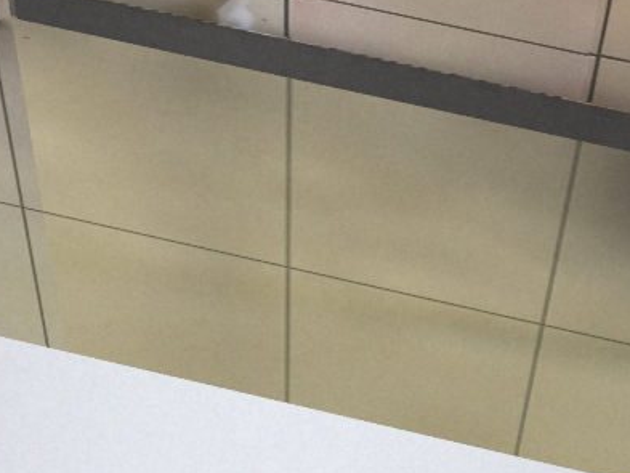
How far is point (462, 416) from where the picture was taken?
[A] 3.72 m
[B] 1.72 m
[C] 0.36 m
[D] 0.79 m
[A] 3.72 m
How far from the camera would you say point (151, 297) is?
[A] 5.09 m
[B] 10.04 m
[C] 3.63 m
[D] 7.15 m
[C] 3.63 m
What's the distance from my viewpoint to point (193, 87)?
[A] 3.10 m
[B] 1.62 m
[A] 3.10 m
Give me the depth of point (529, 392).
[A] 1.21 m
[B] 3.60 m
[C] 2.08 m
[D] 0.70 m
[B] 3.60 m
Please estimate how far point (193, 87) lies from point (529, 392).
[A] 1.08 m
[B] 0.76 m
[B] 0.76 m
